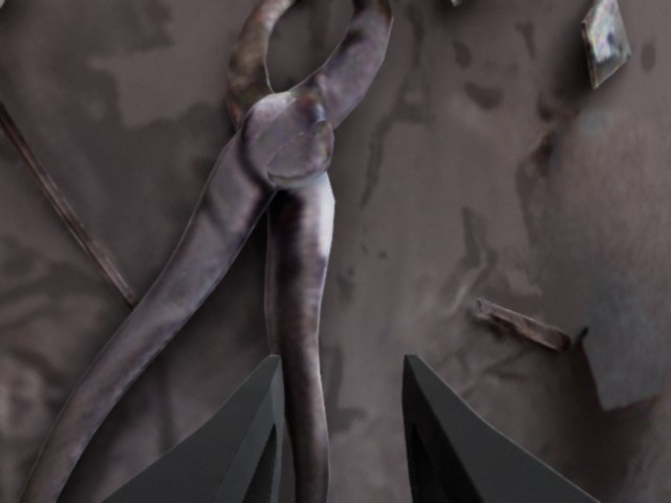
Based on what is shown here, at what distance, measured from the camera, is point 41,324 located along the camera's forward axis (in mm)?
117

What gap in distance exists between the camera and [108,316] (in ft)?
0.407

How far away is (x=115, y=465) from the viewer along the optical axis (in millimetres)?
131

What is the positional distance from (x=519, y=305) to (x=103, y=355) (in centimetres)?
14.4

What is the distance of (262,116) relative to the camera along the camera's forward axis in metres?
0.115

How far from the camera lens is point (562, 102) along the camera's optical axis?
185 mm

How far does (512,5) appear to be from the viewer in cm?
16.7

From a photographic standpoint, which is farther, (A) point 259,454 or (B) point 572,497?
(A) point 259,454

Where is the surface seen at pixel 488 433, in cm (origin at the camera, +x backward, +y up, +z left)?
(-7.4, -2.7, -2.2)

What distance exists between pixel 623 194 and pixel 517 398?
0.095 metres

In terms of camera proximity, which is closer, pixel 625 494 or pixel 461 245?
pixel 461 245

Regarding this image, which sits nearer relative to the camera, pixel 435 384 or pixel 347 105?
pixel 435 384

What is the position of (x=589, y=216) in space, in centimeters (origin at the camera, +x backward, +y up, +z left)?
(-20.1, 1.4, -10.1)

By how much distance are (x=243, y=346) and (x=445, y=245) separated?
0.074m

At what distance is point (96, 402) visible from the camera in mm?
115

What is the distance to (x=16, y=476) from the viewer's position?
0.120 metres
